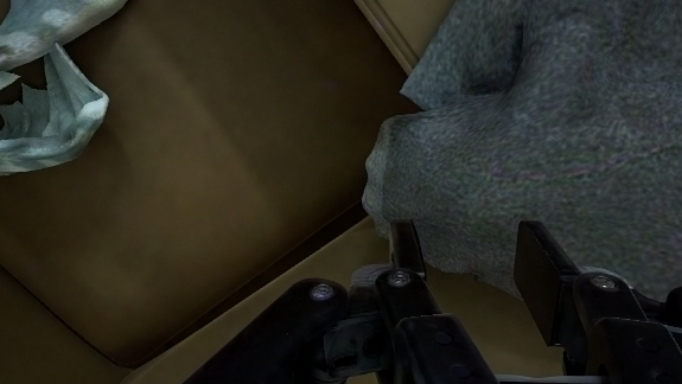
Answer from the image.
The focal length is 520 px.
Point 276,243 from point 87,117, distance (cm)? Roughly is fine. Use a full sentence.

Point 276,243 and point 87,117 sit about 27cm from each other.

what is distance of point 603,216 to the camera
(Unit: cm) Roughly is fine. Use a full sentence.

The estimated depth of point 603,216 from the camera is 26cm.

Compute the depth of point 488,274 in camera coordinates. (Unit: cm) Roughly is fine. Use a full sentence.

Point 488,274 has a depth from the camera of 32cm.

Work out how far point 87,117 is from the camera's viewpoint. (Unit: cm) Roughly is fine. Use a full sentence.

The distance between the lens and point 87,117 is 49cm.

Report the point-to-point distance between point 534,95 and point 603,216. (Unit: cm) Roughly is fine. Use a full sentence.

Point 603,216 lies at a distance from point 534,95 of about 7cm.

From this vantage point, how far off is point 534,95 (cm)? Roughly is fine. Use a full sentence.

Relative to the camera, point 534,95 sits at a depth of 26cm.

